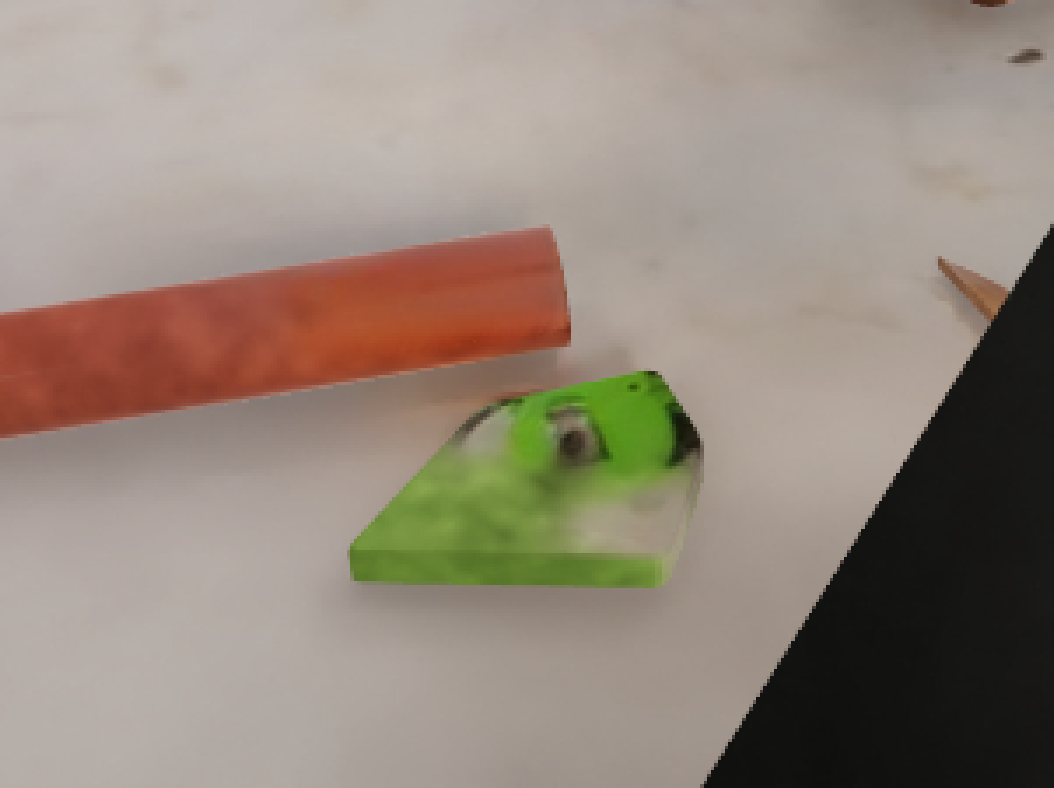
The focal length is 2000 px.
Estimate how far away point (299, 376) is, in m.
0.834
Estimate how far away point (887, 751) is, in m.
0.278
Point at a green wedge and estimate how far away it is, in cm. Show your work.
Position in the image: (516, 506)
Endpoints: (410, 479), (703, 479)
Apparent size = 703 - 410 = 293 px
True size ≈ 11.4 cm
Depth = focal length · true size / apparent size = 2000 · 11.4 / 293 = 77.8 cm
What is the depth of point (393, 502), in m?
0.778
